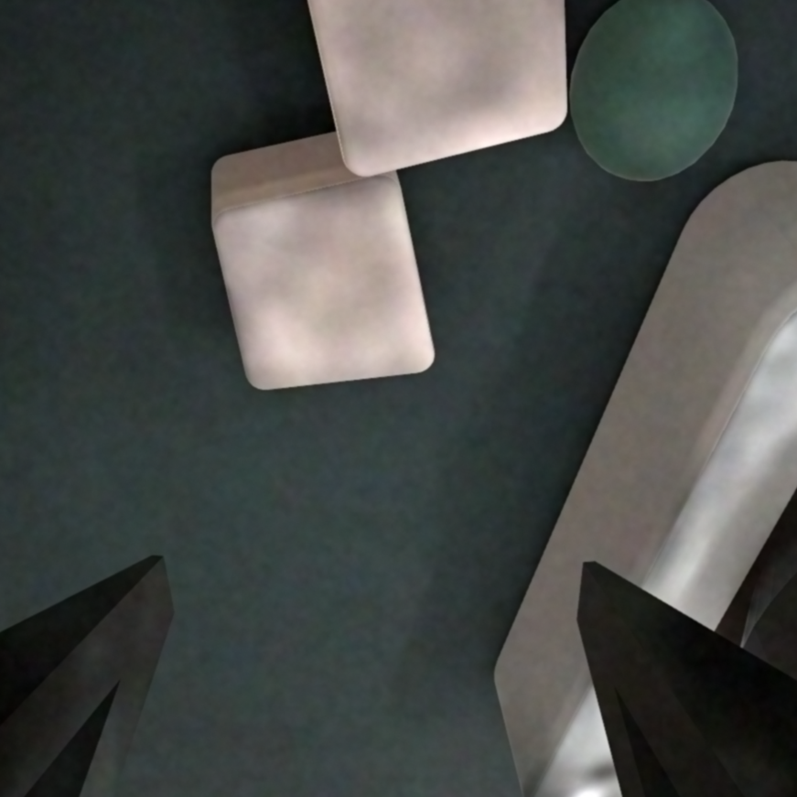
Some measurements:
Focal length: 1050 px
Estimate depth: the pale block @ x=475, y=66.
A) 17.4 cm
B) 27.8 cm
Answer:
A
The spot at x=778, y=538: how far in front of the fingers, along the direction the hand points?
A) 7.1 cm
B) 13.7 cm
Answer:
A
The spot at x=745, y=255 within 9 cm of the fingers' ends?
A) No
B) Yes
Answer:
A
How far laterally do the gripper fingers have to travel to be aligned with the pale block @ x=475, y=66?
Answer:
right: 1.3 cm
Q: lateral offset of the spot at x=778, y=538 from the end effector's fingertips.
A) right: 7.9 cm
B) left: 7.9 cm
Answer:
A
